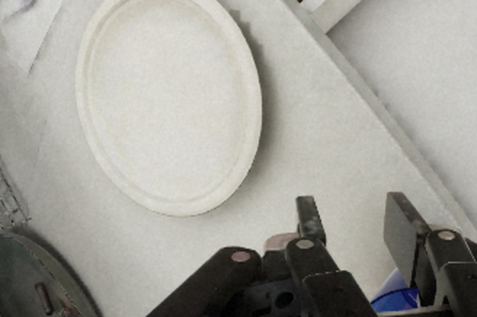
Along the tool axis, the folded cloth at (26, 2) sits beyond the tool tip by 26 cm.
Lining the jaws up with the folded cloth requires a translation of 27 cm to the left and 11 cm up.
